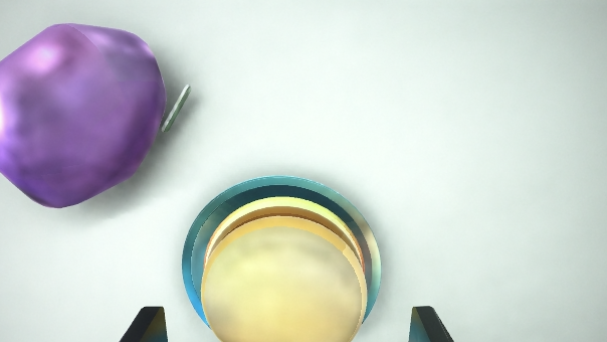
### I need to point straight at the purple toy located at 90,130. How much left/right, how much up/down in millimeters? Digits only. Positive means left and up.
76, 64

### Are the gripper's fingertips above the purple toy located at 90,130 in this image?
No

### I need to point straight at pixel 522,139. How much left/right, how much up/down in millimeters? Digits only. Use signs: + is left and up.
-120, 51

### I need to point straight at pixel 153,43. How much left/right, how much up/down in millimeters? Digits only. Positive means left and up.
70, 98

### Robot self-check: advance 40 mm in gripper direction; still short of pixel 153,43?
Yes

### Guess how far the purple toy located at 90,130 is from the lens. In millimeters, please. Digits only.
161

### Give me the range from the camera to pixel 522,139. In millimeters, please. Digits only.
217

